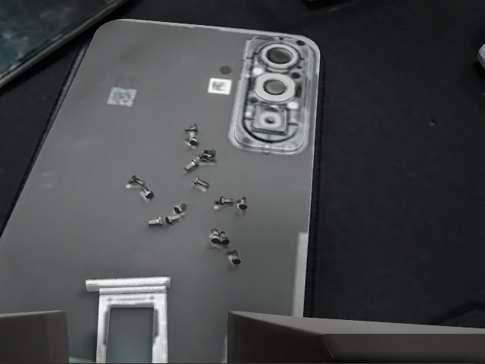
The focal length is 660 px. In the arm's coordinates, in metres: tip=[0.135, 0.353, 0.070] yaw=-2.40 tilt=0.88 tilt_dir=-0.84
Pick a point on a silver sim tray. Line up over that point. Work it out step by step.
Silver sim tray: pixel (129, 290)
Spot straight below the gripper: below the image
Offset right in the image ≈ -0.005 m
Offset up in the image ≈ 0.020 m
Image right, in the arm's axes = (cos(yaw), sin(yaw)) = (cos(-2.40), sin(-2.40)) = (-0.737, -0.675)
Image up, in the arm's axes = (-sin(yaw), cos(yaw)) = (0.675, -0.737)
Move = offset right × image right + offset up × image up = -0.005 × (-0.737, -0.675) + 0.020 × (0.675, -0.737) = (0.017, -0.011) m
Goal = tip + move = (0.135, 0.353) + (0.017, -0.011) = (0.152, 0.342) m
Distance to move = √(0.017² + (-0.011)²) = 0.02025 m
Lined up before moving (within 0.02 m)? 0.02025 ≥ 0.02, so no
